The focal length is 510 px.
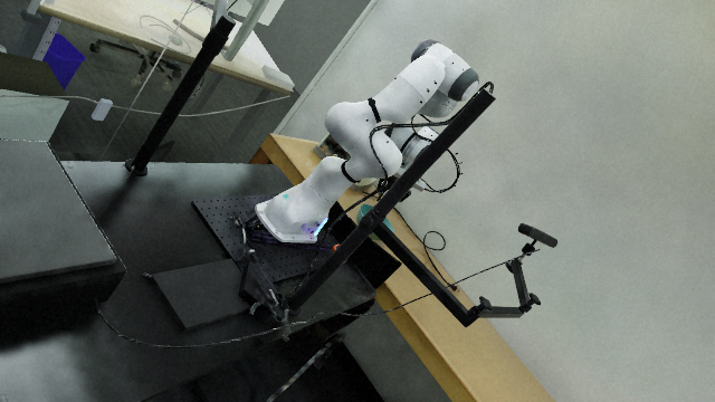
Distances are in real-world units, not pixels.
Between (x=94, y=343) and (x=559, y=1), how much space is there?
6.683ft

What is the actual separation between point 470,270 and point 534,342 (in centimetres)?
38.9

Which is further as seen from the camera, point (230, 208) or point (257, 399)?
point (257, 399)

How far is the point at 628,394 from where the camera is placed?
1.933 metres

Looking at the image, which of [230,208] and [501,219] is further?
[501,219]

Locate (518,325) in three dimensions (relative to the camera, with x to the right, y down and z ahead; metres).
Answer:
(0.680, 0.525, 2.150)

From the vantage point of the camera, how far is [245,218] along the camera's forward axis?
1453 millimetres

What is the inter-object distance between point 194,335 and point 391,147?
687 millimetres

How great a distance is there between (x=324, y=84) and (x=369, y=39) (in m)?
0.333

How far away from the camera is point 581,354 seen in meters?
2.020

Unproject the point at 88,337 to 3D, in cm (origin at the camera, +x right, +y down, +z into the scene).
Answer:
(-47.6, 24.3, 90.4)

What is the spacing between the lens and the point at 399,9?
2458 millimetres

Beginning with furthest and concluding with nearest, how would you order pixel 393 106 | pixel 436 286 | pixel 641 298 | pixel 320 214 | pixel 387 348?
pixel 387 348
pixel 641 298
pixel 320 214
pixel 393 106
pixel 436 286

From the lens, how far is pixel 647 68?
1906mm

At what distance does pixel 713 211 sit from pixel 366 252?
4.032 feet

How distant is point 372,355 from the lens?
252.5cm

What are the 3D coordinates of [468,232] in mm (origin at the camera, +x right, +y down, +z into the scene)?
(494, 142, 2269)

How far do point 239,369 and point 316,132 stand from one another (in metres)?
1.242

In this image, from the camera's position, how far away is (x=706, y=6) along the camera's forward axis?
1.811 meters

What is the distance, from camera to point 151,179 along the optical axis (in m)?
1.330

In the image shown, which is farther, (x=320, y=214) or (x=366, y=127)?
(x=320, y=214)

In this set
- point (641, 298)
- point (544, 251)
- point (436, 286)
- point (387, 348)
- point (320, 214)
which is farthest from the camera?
point (387, 348)

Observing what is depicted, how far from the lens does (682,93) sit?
184.8 cm
